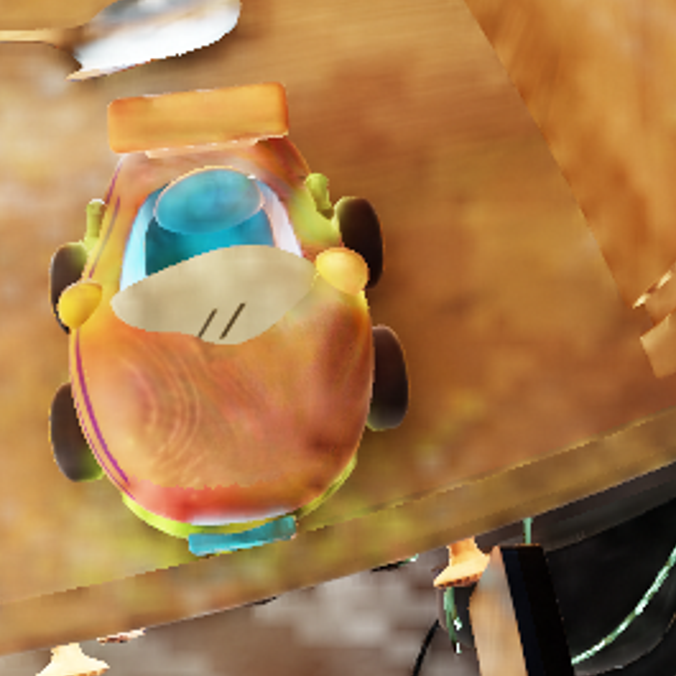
Prompt: Tell me the width of the toy car in the real world.
Response: About 2.7 inches.

Prompt: Length of the toy car?
Response: About 4.6 inches.

Prompt: From the camera's point of view, which is nearer: the toy car or the metal spoon?
Response: The toy car.

Prompt: How far is the metal spoon seen at (100, 47) to the toy car seen at (223, 442)?
Response: About 7.2 inches.

